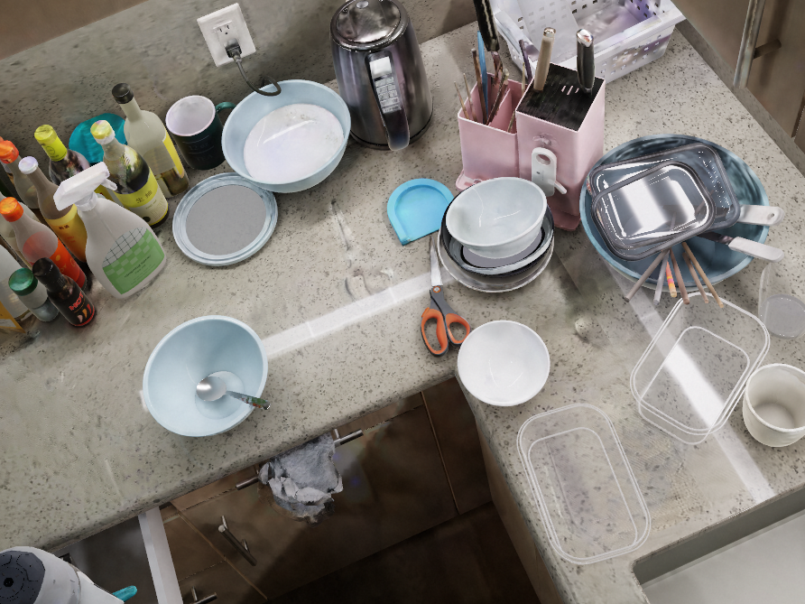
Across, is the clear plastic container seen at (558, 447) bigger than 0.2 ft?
Yes.
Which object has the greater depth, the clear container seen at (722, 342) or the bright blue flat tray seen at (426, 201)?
The bright blue flat tray.
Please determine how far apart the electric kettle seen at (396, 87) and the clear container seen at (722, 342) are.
2 ft.
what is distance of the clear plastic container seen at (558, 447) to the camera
5 ft.
